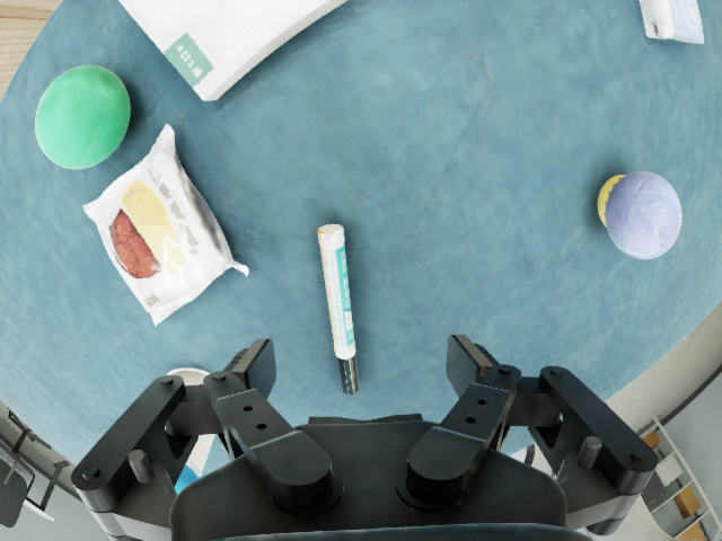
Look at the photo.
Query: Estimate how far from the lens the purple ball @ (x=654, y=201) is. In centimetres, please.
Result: 13.8cm.
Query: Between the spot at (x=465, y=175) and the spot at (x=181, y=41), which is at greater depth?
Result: The spot at (x=465, y=175).
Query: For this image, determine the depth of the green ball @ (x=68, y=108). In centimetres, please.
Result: 9.6cm.
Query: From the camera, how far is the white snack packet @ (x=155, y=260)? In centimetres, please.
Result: 17.2cm.
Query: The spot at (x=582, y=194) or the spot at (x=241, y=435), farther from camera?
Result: The spot at (x=582, y=194).
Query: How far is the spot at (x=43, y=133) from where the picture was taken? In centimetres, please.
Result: 9.5cm.
